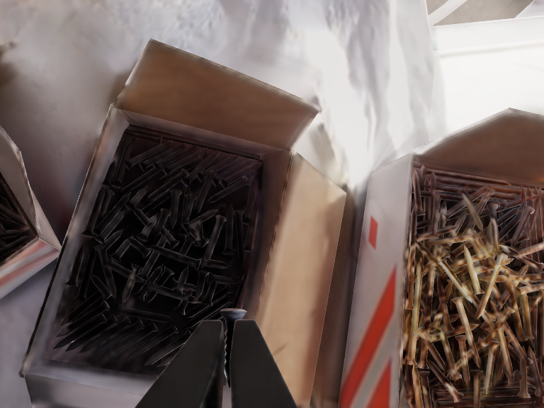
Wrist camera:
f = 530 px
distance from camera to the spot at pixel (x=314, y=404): 0.265 metres
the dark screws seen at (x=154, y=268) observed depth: 0.231 metres
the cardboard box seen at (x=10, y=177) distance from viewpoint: 0.184 metres
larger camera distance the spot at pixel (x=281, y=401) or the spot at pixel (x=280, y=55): the spot at pixel (x=280, y=55)
